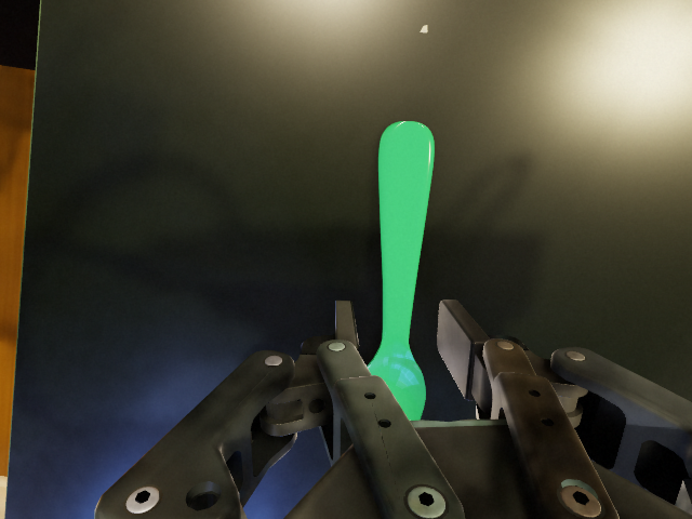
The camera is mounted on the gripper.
How far away does pixel 81,221 sit from the point where this was shot in mm? Just the number.
169
what depth is pixel 620,212 at
I need it in mm. Just the number.
180
Estimate how far from the lens the green spoon at 399,189 is. I need it in mm. Just the number.
165
How much further from the lens than pixel 129,49 is pixel 550,235 in mm? Just the number.
34
How far is pixel 550,235 to the green spoon at 399,189 in mm? Just the number.
74
Tell me the distance from the viewpoint to pixel 168,369. I need it in mm. Just the number.
198
From the camera, how far is pixel 615,309 in mm? Just the number.
198
